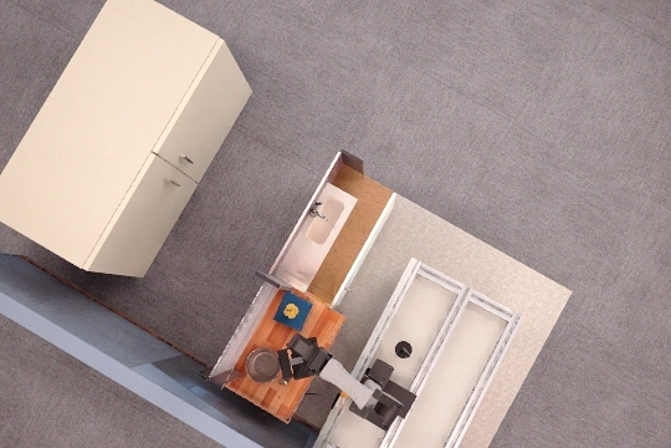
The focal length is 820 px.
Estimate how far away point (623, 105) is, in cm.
345.1
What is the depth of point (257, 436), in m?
2.652
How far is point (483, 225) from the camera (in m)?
3.415
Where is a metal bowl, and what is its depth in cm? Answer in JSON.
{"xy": [256, 366], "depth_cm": 282.2}
